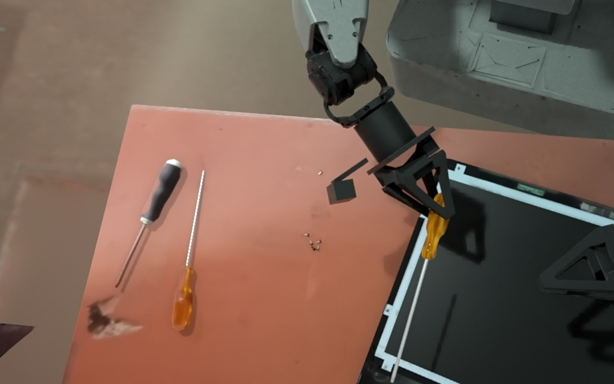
Point x=498, y=24 is less than 700mm from camera, true?
(a) No
(b) Yes
a
What distance is there between the orange handled screwdriver near x=432, y=225 and point x=570, y=372?
(a) 247mm
(b) 126mm
a
What's the camera's distance to the orange handled screwdriver near x=432, y=225?
(a) 483mm
(b) 726mm
(c) 322mm
(d) 214mm
b
What's the camera's distance to point x=439, y=163?
(a) 465mm
(b) 713mm
(c) 304mm
(d) 198mm
b
